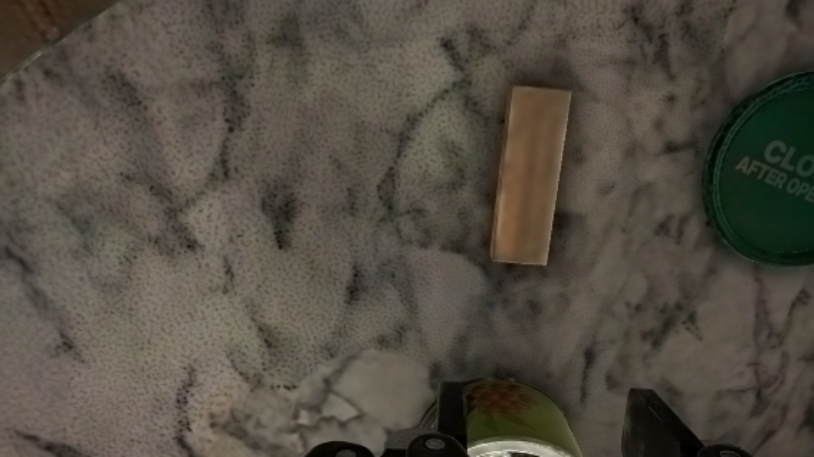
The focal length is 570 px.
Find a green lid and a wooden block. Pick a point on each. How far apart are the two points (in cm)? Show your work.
Green lid: pixel (797, 168), depth ≈ 25.7 cm
Wooden block: pixel (544, 137), depth ≈ 24.3 cm
Gap across the image ≈ 11.8 cm
Depth gap = 25.7 − 24.3 = 1.4 cm
Total distance = √(gap across the image² + depth gap²) = √(11.8² + 1.4²) = 11.9 cm
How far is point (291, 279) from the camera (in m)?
0.277
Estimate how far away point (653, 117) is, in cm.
25.5
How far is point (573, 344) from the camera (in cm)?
28.7
